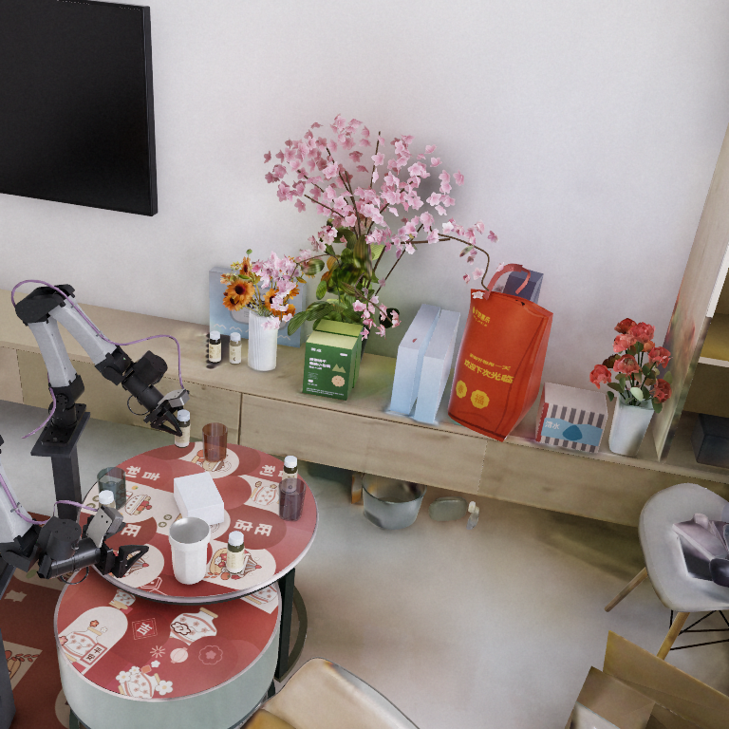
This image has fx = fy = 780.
### So how far is the green box at x=336, y=382 from the point at x=670, y=364? No need to be exact.
About 1.0 metres apart.

### From the camera, how far is the red shopping bag at x=497, y=348? No need to be exact.
Estimated at 2.3 metres.

### How far into the scene is the green box at x=336, y=382, counting from the camera? No need to be exact.
It's 2.5 metres away.

### How far does the point at x=494, y=279 lie from the point of view of this shot? No need to be exact.
The depth is 2.3 metres.

